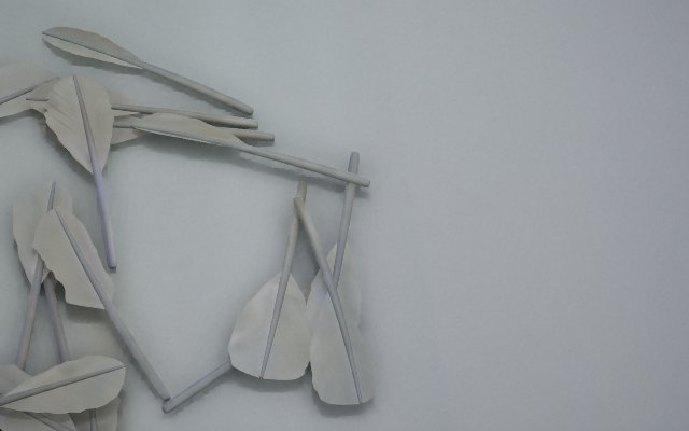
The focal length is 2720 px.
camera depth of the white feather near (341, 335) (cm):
80.5
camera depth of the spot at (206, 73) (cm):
86.1
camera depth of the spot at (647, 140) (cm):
85.5
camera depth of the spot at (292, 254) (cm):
82.0
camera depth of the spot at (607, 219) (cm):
83.8
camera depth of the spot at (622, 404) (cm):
80.2
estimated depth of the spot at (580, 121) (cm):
85.8
